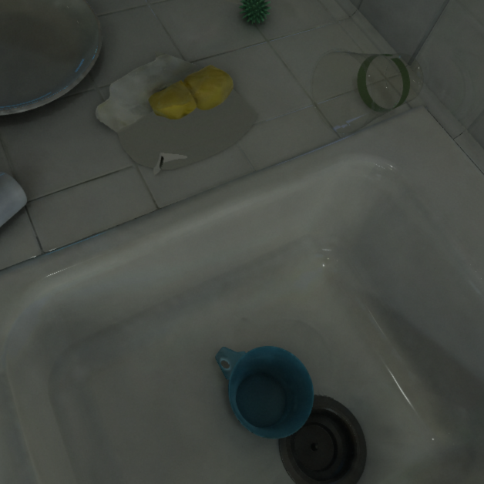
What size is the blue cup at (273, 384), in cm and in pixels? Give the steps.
Real span ~ 9.3 cm
Edge pixels: (229, 399), (309, 373)
Span in the image = sqrt((309 - 229)**2 + (399 - 373)**2) = 84 px
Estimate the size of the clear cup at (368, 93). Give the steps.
Real span ~ 12.2 cm
Edge pixels: (309, 89), (416, 97)
Span in the image = sqrt((416 - 309)**2 + (97 - 89)**2) = 107 px
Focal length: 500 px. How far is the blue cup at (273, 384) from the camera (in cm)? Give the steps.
Depth = focal length * real span / span in the image = 500 * 9.3 / 84 = 55.4 cm
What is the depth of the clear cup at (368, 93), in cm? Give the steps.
Depth = focal length * real span / span in the image = 500 * 12.2 / 107 = 57.0 cm
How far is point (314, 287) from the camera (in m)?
0.677
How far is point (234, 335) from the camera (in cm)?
63.0
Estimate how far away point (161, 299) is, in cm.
59.1
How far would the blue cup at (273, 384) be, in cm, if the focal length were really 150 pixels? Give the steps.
Depth = focal length * real span / span in the image = 150 * 9.3 / 84 = 16.6 cm
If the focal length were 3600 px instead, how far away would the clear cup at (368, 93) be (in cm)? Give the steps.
Depth = focal length * real span / span in the image = 3600 * 12.2 / 107 = 410.5 cm
